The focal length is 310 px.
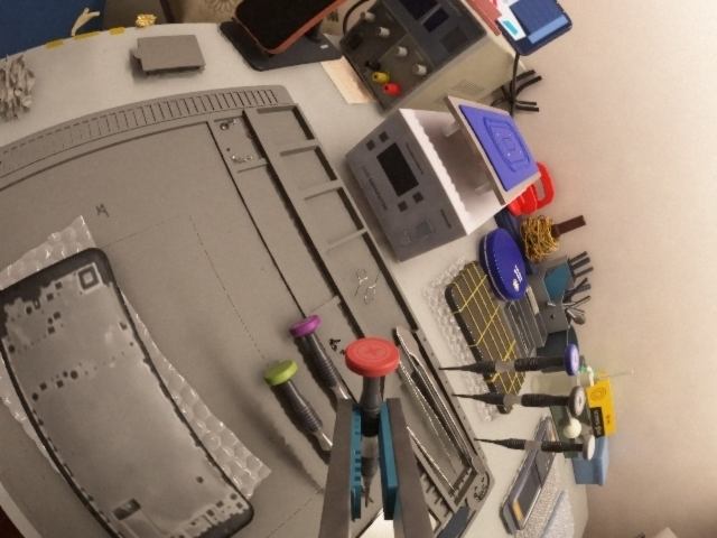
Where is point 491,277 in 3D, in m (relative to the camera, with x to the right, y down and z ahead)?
(0.152, 0.010, 0.333)

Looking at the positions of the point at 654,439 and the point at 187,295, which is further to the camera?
the point at 654,439

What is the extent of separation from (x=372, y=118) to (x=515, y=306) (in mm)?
301

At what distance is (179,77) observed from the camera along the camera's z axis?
17.4cm

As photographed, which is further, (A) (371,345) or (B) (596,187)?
(B) (596,187)

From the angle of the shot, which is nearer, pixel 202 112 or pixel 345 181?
pixel 202 112

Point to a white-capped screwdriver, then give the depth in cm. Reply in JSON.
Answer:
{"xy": [513, 443], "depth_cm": 20.8}

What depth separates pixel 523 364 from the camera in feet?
0.58

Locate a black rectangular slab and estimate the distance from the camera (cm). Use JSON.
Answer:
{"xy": [483, 323], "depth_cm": 28.3}

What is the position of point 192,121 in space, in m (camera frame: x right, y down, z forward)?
(-0.112, -0.099, 0.170)

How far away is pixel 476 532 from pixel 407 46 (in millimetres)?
520

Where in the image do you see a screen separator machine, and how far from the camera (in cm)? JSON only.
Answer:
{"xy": [413, 157], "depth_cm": 20.7}

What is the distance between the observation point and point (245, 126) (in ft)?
0.66

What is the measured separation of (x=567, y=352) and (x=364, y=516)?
0.17 meters

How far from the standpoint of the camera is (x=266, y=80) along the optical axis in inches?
8.89

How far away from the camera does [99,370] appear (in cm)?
10.1

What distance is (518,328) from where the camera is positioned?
37.0 cm

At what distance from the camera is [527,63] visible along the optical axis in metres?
0.32

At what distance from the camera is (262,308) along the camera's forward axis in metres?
0.17

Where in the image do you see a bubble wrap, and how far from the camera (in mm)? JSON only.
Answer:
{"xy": [463, 358], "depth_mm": 272}

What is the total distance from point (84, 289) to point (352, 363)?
130 millimetres
